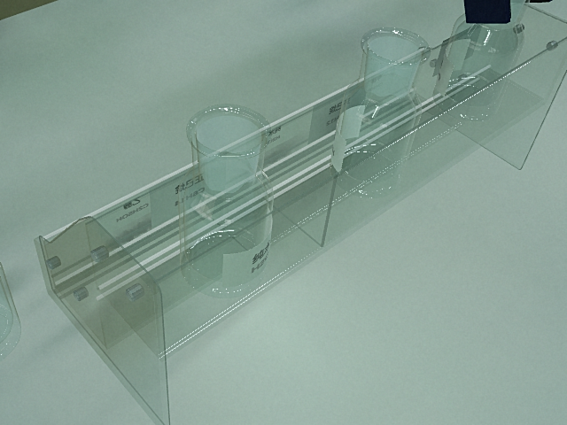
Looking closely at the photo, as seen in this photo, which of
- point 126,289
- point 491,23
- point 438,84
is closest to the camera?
point 126,289

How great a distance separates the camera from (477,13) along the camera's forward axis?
1.241 ft

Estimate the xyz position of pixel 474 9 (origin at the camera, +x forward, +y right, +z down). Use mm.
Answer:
(379, 109, -116)

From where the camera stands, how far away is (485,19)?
37.7 centimetres

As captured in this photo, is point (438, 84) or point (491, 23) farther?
point (438, 84)

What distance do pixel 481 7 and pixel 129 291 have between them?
0.822 ft

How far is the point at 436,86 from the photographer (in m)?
0.435

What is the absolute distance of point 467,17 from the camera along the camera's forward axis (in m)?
0.385

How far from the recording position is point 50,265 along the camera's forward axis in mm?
356

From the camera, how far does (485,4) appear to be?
0.372 meters

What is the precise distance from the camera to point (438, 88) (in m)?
0.430

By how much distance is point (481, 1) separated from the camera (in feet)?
1.223

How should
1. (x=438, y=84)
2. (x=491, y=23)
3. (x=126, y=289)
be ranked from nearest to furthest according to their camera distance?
(x=126, y=289), (x=491, y=23), (x=438, y=84)

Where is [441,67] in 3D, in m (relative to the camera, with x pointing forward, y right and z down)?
(0.426, 0.101, -0.093)

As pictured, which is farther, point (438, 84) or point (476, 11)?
point (438, 84)

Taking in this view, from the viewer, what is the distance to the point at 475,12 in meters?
0.379

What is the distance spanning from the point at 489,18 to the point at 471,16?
0.038 ft

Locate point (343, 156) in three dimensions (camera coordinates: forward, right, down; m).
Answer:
(0.372, 0.034, -0.032)

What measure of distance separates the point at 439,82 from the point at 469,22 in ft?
0.168

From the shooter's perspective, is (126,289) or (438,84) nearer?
(126,289)

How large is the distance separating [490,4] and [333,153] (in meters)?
0.120
